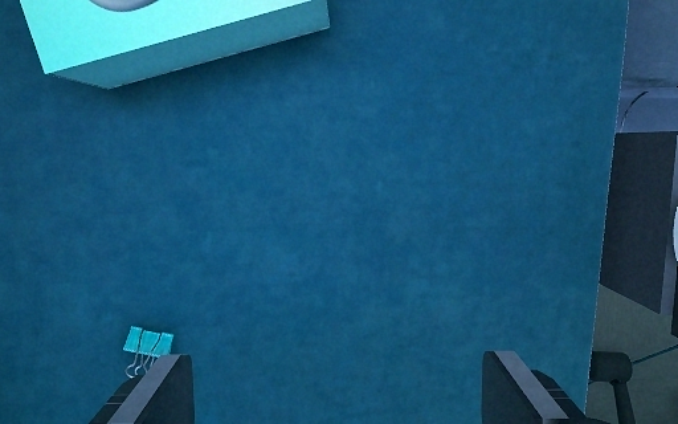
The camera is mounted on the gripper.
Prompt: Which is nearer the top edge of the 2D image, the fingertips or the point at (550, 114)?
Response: The point at (550, 114).

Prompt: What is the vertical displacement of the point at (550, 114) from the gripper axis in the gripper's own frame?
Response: Up 75 mm.

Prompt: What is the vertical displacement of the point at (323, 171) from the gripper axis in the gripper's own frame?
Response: Up 34 mm.

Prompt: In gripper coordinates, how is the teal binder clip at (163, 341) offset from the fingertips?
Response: Left 128 mm, down 91 mm, forward 270 mm.

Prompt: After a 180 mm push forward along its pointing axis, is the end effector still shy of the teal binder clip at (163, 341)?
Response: Yes.

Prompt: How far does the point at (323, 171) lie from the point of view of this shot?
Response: 422 mm.

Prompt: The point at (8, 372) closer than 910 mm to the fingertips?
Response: Yes.

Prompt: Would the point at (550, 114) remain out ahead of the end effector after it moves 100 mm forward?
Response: Yes.

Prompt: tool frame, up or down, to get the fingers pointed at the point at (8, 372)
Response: Down.

